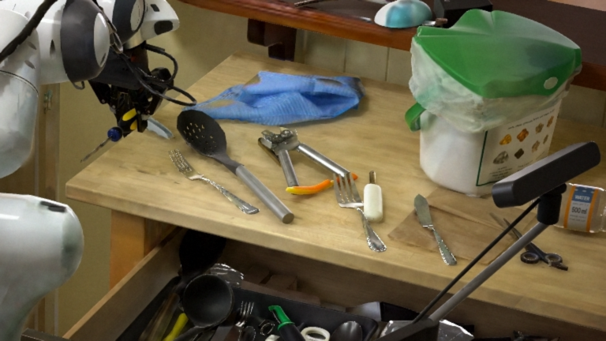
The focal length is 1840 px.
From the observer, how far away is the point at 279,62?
3.383 metres

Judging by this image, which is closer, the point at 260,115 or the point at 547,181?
the point at 547,181

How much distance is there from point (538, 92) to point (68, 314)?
1.406 m

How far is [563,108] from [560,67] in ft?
1.347

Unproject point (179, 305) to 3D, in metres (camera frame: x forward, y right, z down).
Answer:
(2.889, -0.194, 0.212)

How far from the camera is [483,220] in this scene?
283.5 cm

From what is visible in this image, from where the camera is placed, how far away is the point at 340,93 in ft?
10.406

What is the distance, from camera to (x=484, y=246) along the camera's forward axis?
2.757m

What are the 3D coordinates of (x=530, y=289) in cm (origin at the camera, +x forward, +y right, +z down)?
(265.0, 32.8, 17.1)

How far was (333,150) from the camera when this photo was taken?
3045 millimetres

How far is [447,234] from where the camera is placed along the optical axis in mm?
2784

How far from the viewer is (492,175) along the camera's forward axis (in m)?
2.904

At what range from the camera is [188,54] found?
11.544 feet

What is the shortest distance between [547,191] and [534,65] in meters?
0.785

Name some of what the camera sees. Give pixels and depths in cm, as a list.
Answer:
- white bucket (492, 122): 283.6 cm
- steel spreader (424, 204): 283.9 cm
- black ladle (204, 312): 286.1 cm
- blue cloth (263, 97): 316.6 cm

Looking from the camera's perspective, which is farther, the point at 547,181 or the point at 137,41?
the point at 137,41

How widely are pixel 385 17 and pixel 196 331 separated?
67.1cm

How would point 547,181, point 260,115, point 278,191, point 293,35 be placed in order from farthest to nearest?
point 293,35, point 260,115, point 278,191, point 547,181
